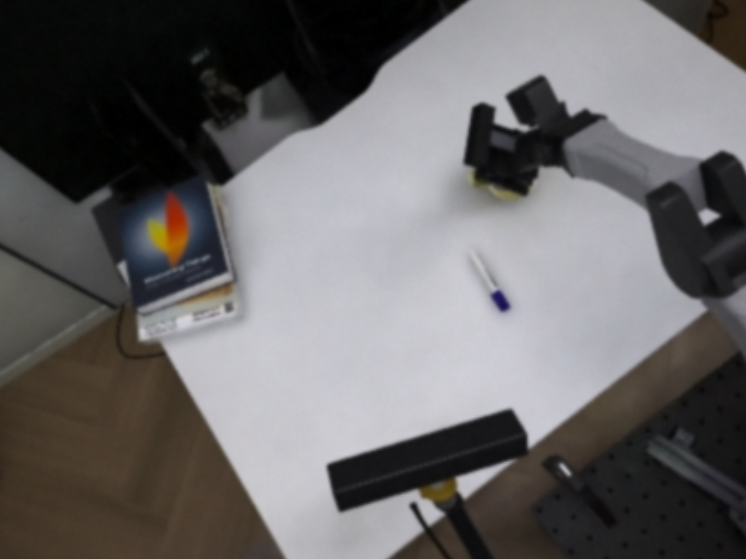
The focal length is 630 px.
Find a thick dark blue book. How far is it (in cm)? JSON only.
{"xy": [179, 225], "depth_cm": 126.4}
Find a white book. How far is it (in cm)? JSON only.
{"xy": [157, 324], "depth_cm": 124.7}
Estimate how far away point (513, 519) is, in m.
1.651
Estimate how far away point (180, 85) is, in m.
1.529
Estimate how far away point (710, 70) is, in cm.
118.8
